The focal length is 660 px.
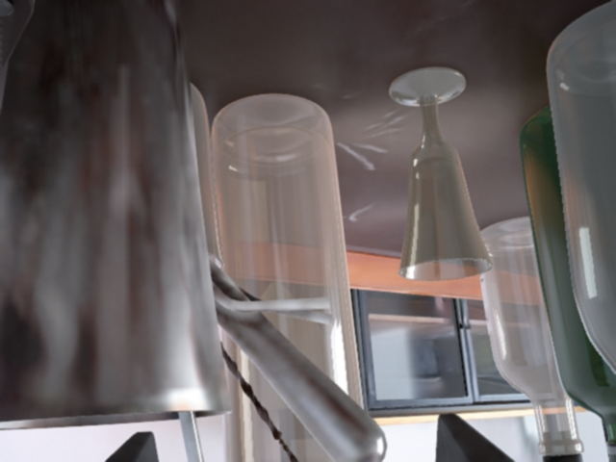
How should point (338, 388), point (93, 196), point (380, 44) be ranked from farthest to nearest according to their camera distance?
point (380, 44)
point (338, 388)
point (93, 196)

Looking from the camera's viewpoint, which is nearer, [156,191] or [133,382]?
[133,382]

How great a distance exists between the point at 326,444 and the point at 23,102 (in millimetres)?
179

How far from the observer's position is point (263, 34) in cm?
31.1

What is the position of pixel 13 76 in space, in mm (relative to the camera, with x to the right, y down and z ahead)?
(-102, -54, 231)

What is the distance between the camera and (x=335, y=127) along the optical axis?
1.365ft

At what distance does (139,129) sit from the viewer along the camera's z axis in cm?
22.2

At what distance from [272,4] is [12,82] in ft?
0.378

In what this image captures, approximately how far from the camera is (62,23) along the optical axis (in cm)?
22.8

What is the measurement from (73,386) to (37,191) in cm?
6.3

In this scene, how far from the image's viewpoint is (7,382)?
0.602 feet

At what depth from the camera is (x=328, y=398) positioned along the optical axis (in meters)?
0.285

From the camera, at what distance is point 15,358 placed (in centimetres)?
18.6

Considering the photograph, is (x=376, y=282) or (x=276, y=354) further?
(x=376, y=282)

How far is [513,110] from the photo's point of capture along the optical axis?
40.4 centimetres

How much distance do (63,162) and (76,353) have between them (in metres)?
0.062

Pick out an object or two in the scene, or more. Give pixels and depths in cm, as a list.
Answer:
- steel muddler (303, 398): 28.6 cm
- small clear footed glass (439, 229): 32.2 cm

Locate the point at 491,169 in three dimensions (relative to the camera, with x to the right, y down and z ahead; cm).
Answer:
(13.9, -4.6, 50.4)
